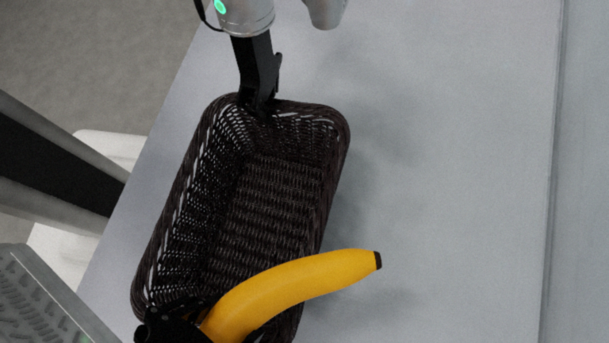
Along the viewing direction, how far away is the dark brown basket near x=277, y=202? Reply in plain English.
I'd estimate 20.8 inches.
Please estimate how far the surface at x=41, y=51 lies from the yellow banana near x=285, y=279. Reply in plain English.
They're about 76.0 inches apart.
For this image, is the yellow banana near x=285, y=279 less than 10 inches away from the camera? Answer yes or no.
no
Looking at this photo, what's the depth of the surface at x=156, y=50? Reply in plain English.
Somewhere near 64.3 inches.
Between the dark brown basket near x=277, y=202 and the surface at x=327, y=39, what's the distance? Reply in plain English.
Approximately 11.5 inches.
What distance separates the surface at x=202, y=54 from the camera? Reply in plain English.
About 25.4 inches.
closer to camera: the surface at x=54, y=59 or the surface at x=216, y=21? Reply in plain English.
The surface at x=216, y=21 is closer.
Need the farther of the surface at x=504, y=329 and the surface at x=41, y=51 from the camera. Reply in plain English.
The surface at x=41, y=51 is the farther one.
